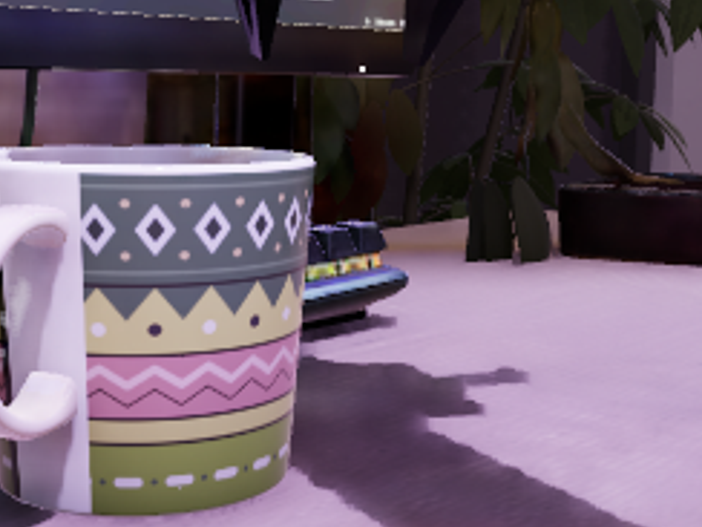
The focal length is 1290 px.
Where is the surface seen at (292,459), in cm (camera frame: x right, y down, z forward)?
(-1.5, 5.0, 33.2)

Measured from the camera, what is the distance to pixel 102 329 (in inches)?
10.81

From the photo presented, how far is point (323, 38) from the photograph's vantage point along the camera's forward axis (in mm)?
575

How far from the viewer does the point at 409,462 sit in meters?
0.331

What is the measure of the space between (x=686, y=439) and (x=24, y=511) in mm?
180

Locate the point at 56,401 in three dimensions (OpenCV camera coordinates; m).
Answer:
(-0.063, 0.030, 0.275)

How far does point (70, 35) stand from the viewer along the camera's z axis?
0.468 m

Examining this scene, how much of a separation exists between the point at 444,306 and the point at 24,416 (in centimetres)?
30.9

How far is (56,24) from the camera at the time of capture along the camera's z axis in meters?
0.463

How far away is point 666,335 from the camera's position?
0.503 m

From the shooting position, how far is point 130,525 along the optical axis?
281 millimetres

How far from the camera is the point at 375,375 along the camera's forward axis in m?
0.426

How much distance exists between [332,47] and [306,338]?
6.23 inches
